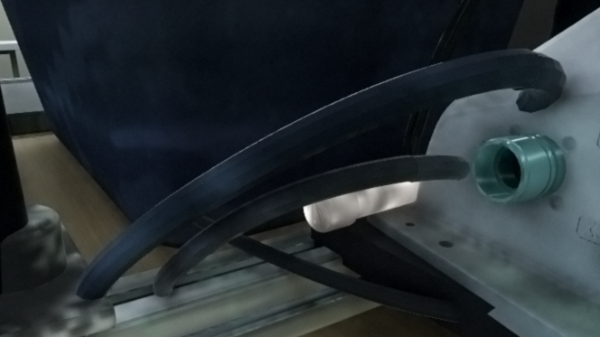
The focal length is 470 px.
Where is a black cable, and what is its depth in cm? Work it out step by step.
Location: (164, 285)
Opposite edges: (159, 271), (406, 155)
Size in pixels = sqrt((406 - 159)^2 + (271 - 155)^2) = 273 px
True size: about 9.6 cm
Distance from the camera = focal length * true size / size in pixels = 470 * 9.6 / 273 = 16.5 cm
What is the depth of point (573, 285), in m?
0.159
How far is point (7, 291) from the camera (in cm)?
16.9
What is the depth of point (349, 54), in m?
0.304
